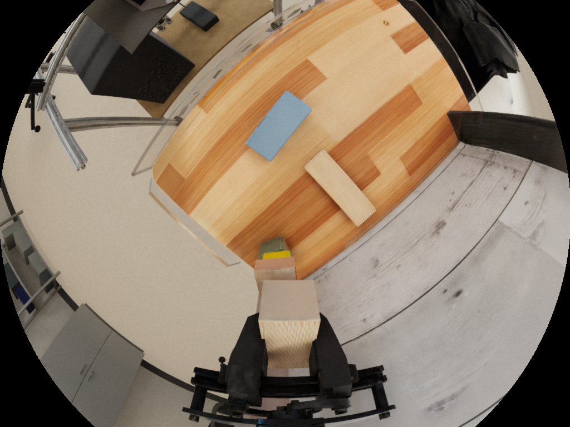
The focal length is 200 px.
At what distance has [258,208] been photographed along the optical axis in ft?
0.729

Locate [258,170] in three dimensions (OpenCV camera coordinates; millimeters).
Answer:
(-29, -45, 206)

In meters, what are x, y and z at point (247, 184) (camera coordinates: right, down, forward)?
(-0.041, -0.031, 0.212)

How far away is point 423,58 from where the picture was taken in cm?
14.7

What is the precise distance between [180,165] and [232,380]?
214 mm

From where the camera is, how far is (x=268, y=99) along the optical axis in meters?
0.177

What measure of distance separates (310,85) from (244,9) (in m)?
0.557

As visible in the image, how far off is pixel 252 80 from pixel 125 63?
33.7cm

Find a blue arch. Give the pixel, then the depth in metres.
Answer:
[273, 127], 0.161 metres

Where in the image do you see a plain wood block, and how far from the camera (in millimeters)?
(323, 174), 200 millimeters

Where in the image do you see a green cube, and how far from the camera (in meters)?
(265, 247), 0.224 meters

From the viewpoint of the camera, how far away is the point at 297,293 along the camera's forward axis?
0.097 metres

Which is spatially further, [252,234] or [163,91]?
[163,91]

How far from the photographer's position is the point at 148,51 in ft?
0.808

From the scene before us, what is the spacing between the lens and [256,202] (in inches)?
8.64

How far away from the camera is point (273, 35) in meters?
0.148

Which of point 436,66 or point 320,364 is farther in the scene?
point 436,66

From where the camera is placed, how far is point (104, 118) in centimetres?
26.7

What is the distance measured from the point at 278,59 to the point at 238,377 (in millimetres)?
251

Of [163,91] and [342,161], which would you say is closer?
[342,161]
